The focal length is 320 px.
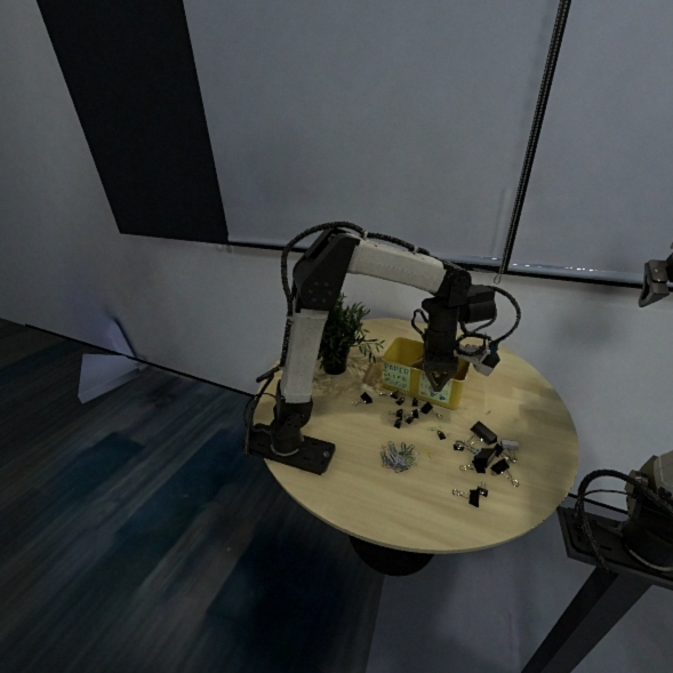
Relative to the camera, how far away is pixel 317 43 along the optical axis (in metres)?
0.872

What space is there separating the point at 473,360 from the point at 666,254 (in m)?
0.634

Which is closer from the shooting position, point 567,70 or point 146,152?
point 567,70

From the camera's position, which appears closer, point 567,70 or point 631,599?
point 631,599

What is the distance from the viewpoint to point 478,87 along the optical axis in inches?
30.57

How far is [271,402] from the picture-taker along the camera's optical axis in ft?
2.748

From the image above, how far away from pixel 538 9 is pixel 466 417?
0.933 m

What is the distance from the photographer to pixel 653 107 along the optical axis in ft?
2.211

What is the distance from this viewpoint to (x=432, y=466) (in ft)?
2.154

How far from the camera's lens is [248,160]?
113.2cm

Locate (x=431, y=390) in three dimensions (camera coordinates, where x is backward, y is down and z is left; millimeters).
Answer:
(-786, 132, -234)

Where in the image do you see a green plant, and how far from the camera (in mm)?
(347, 326), 812 mm

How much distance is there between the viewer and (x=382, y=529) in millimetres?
556

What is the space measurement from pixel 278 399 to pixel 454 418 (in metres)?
0.429

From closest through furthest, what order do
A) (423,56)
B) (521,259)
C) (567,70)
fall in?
(567,70), (423,56), (521,259)

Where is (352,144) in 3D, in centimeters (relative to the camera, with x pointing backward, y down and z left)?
(-96.2, -59.6, -4.9)

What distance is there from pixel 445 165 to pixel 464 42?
0.876ft

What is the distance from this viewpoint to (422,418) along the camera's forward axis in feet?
2.526
